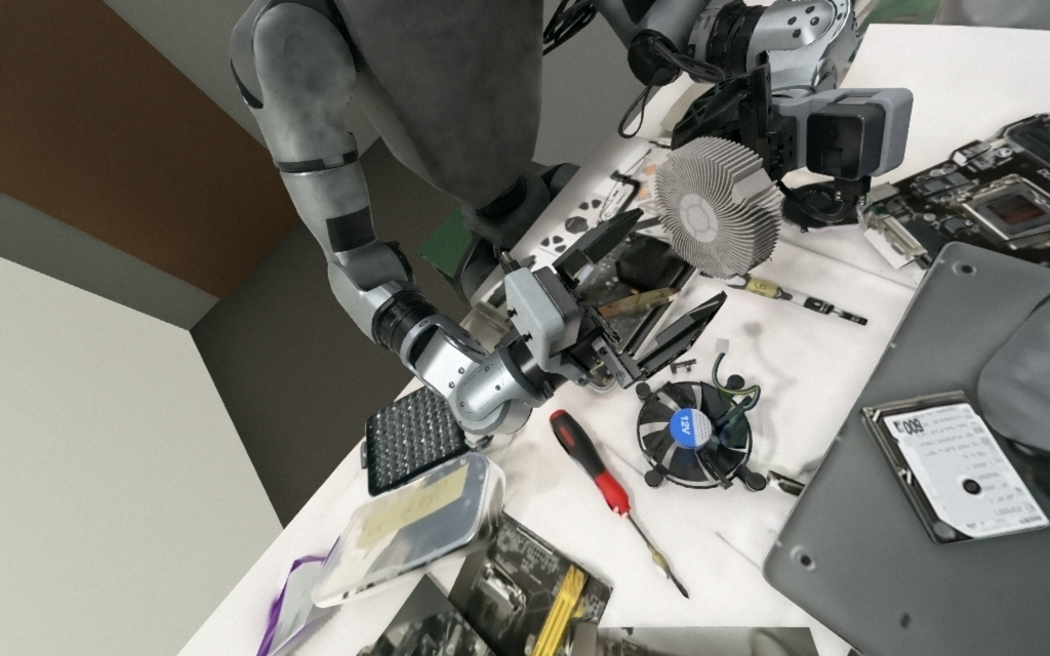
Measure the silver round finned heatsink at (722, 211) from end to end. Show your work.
True size ≈ 8.3 cm
Edges: (683, 145), (755, 266)
Apparent size = √((755 − 683)² + (266 − 145)²) = 141 px
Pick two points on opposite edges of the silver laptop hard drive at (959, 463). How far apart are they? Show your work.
True size ≈ 7.2 cm
Edges: (905, 496), (996, 442)
Apparent size = √((996 − 905)² + (496 − 442)²) = 106 px
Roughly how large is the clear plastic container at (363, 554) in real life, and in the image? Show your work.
True size ≈ 20.7 cm
Edges: (315, 577), (505, 486)
Apparent size = √((505 − 315)² + (577 − 486)²) = 211 px
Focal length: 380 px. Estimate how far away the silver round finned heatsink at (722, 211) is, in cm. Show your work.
Distance = focal length × true size / apparent size = 380 × 8.3 / 141 = 22.4 cm
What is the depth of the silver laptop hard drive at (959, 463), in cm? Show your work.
Distance = focal length × true size / apparent size = 380 × 7.2 / 106 = 25.8 cm
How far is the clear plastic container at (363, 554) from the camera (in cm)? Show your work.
Distance = focal length × true size / apparent size = 380 × 20.7 / 211 = 37.3 cm
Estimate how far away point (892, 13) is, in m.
0.456
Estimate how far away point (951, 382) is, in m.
0.296
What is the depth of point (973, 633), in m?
0.240
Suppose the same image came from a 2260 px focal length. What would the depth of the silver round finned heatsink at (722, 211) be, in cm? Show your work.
Distance = focal length × true size / apparent size = 2260 × 8.3 / 141 = 133.0 cm
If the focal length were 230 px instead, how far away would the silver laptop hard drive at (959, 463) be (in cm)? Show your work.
Distance = focal length × true size / apparent size = 230 × 7.2 / 106 = 15.6 cm
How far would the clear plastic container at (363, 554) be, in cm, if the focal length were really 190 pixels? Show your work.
Distance = focal length × true size / apparent size = 190 × 20.7 / 211 = 18.6 cm
